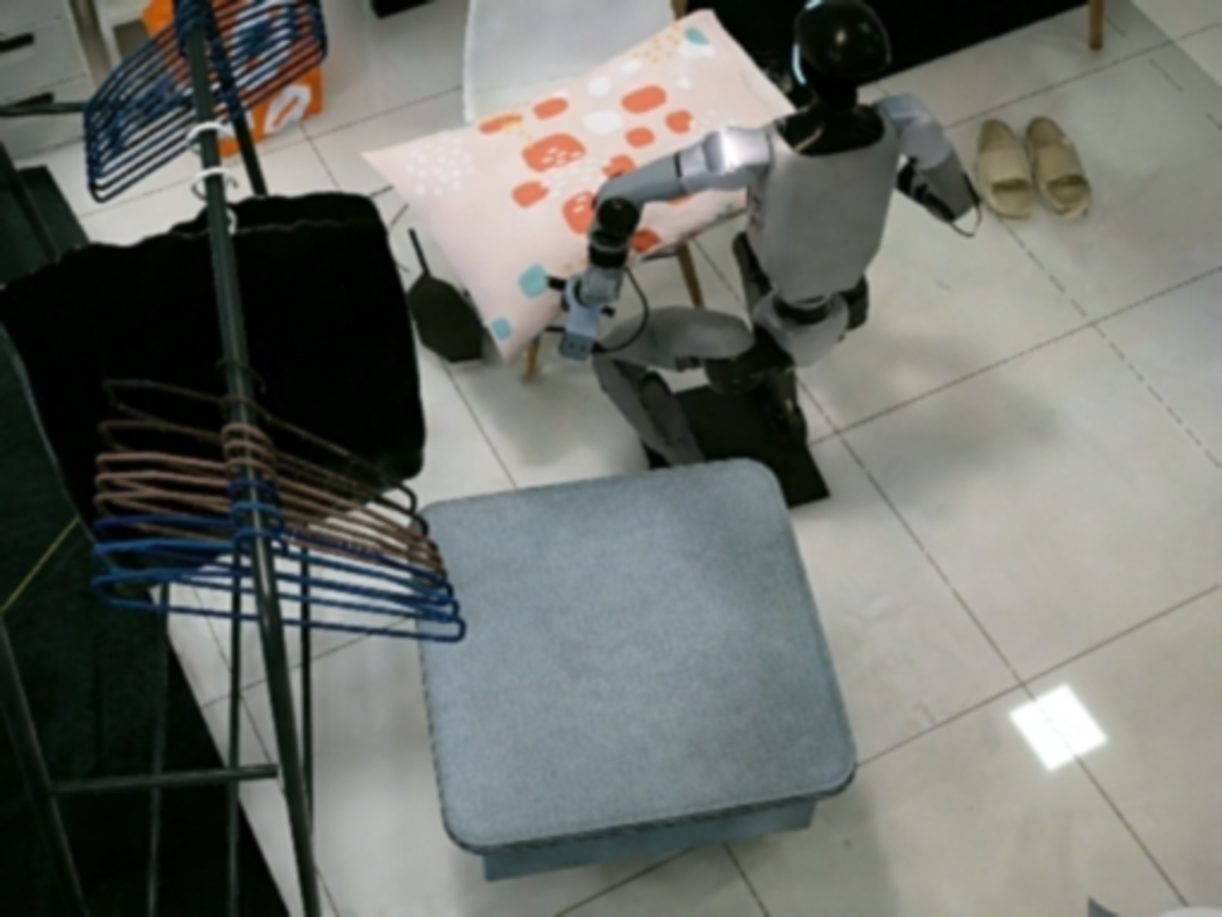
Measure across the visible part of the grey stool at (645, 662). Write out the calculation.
Actual size ≈ 60.2 cm
Edges: (424, 697), (825, 635)
Size in pixels = √((825 - 424)² + (697 - 635)²) = 406 px
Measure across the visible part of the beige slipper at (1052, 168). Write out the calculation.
Actual size ≈ 10.2 cm
Edges: (1036, 175), (1080, 158)
Size in pixels = √((1080 - 1036)² + (175 - 158)²) = 47 px
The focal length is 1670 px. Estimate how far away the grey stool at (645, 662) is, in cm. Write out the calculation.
Depth = focal length × actual size / size in pixels = 1670 × 60.2 / 406 = 247.6 cm
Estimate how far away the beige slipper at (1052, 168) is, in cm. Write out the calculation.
Depth = focal length × actual size / size in pixels = 1670 × 10.2 / 47 = 362.4 cm
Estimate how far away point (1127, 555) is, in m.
3.043
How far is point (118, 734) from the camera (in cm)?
279.9
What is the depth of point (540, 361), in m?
3.288
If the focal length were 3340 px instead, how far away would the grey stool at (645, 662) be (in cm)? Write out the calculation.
Depth = focal length × actual size / size in pixels = 3340 × 60.2 / 406 = 495.2 cm
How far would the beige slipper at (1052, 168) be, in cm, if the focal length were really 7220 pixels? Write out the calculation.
Depth = focal length × actual size / size in pixels = 7220 × 10.2 / 47 = 1566.9 cm
